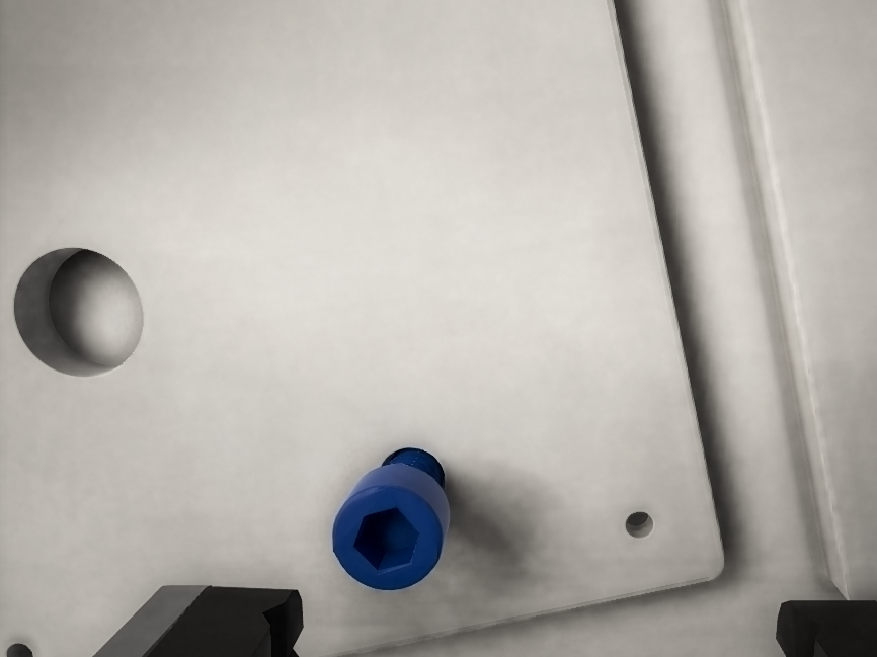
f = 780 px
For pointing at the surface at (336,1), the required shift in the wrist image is up.
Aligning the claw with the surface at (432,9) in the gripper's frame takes 1.3 cm to the left and 7.5 cm up.
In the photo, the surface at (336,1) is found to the left of the gripper.
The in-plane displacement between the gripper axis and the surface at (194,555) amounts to 4.8 cm to the left and 0.2 cm up.
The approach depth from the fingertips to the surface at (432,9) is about 1.8 cm.
